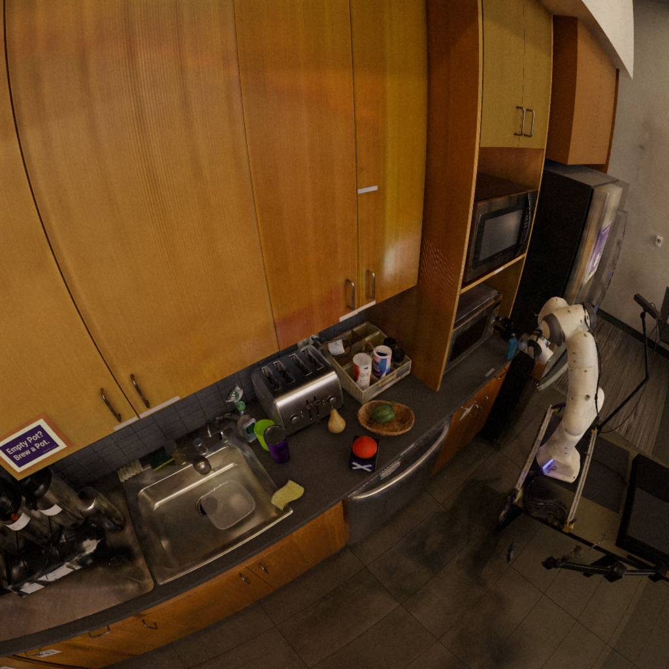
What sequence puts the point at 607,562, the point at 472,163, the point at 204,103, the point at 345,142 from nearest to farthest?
the point at 204,103 < the point at 345,142 < the point at 472,163 < the point at 607,562

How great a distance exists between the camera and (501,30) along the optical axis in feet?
2.045

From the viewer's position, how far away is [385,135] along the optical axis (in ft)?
2.750

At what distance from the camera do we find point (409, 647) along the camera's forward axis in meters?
1.164

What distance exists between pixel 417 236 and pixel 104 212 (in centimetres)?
97.0

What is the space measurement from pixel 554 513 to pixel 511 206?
1.199 m

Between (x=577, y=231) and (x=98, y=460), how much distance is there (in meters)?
2.221

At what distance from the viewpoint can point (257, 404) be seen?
1442 mm

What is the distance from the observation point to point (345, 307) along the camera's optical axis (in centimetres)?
108.7

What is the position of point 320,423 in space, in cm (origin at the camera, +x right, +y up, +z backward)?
(-5.7, -36.5, -135.2)

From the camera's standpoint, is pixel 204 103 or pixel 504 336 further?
pixel 504 336

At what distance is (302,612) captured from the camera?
4.452ft

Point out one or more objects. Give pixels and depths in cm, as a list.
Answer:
- silver toaster [289,391]: 122.7 cm
- cabinet door [217,596]: 103.5 cm
- dishwasher door [402,473]: 123.1 cm

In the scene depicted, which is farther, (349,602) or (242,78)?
(349,602)

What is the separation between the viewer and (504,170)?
1284mm

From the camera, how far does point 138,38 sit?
376 millimetres

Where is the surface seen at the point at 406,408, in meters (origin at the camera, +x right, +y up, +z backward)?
(0.290, -0.298, -1.319)

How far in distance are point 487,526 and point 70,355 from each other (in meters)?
2.157
